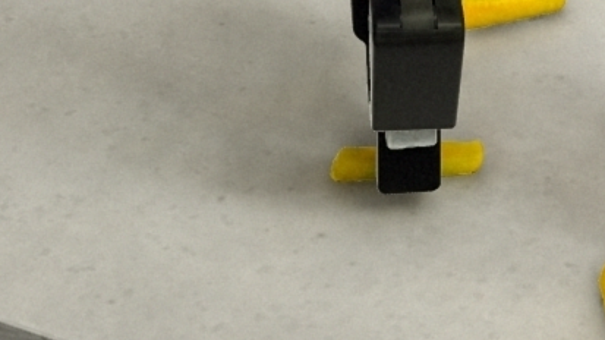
Which of point x=221, y=106 and point x=444, y=65 is the camera farther from?

point x=221, y=106

Tell me whether point x=440, y=31 is closer to the camera than point x=110, y=290. Answer yes or no.

yes

Tell me the distance between the camera and point x=150, y=309.

around 0.574m

